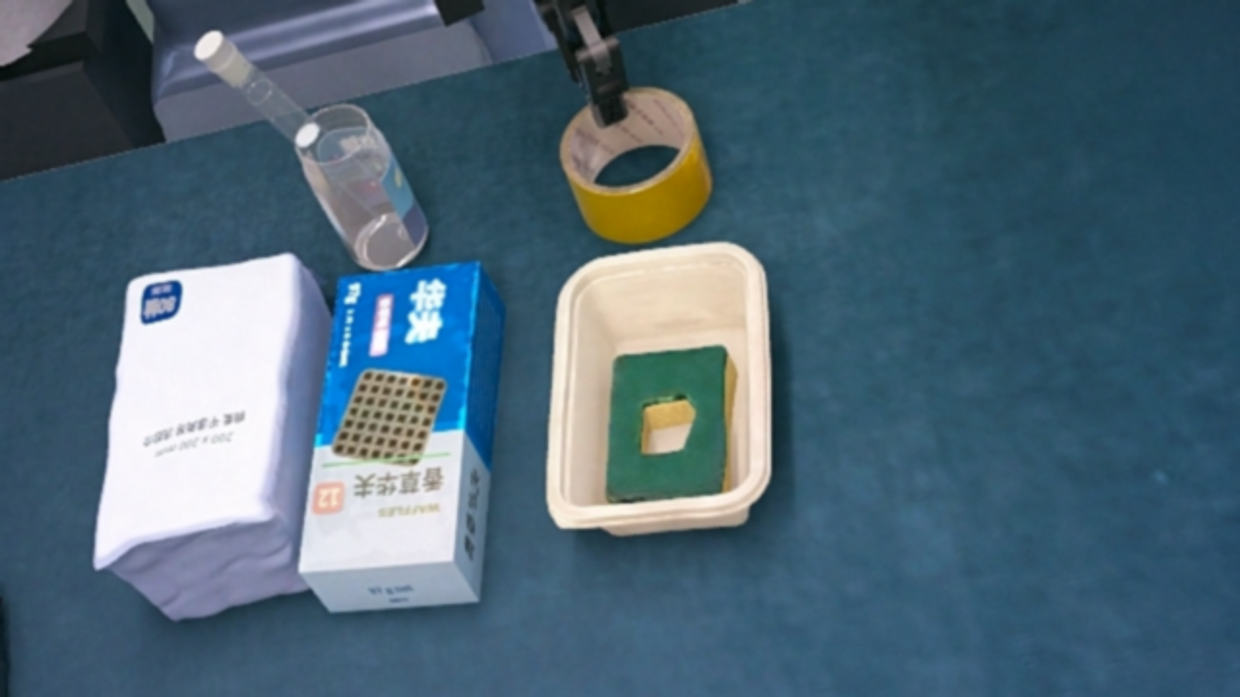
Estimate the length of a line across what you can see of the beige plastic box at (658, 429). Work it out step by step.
True size ≈ 17.5 cm
Opposite edges: (658, 247), (658, 532)
Size in pixels = 532 - 247 = 285 px
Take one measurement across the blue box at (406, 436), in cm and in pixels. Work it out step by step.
True size ≈ 10.7 cm
Opposite edges: (317, 428), (493, 444)
Size in pixels = √((493 - 317)² + (444 - 428)²) = 177 px
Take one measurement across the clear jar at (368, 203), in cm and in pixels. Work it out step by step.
True size ≈ 11.6 cm
Opposite edges: (321, 110), (400, 266)
Size in pixels = √((400 - 321)² + (266 - 110)²) = 175 px
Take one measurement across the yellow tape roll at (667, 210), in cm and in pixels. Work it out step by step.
True size ≈ 8.7 cm
Opposite edges: (573, 191), (701, 141)
Size in pixels = √((701 - 573)² + (191 - 141)²) = 137 px
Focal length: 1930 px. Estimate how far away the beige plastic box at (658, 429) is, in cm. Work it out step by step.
Distance from the camera = focal length · true size / size in pixels = 1930 · 17.5 / 285 = 118.5 cm
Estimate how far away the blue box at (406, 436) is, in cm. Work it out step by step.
Distance from the camera = focal length · true size / size in pixels = 1930 · 10.7 / 177 = 116.7 cm
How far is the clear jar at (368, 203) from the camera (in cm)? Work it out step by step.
Distance from the camera = focal length · true size / size in pixels = 1930 · 11.6 / 175 = 127.9 cm
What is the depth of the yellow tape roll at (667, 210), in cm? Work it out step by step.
Distance from the camera = focal length · true size / size in pixels = 1930 · 8.7 / 137 = 122.6 cm
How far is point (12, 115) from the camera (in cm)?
152.0
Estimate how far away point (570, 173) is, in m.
1.229
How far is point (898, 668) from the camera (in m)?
1.037
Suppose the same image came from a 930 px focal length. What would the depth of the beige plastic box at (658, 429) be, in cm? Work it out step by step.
Distance from the camera = focal length · true size / size in pixels = 930 · 17.5 / 285 = 57.1 cm
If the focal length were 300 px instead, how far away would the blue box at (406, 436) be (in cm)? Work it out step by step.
Distance from the camera = focal length · true size / size in pixels = 300 · 10.7 / 177 = 18.1 cm
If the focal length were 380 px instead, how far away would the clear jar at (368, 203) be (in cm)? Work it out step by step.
Distance from the camera = focal length · true size / size in pixels = 380 · 11.6 / 175 = 25.2 cm
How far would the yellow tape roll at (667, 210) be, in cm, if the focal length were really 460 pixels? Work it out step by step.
Distance from the camera = focal length · true size / size in pixels = 460 · 8.7 / 137 = 29.2 cm
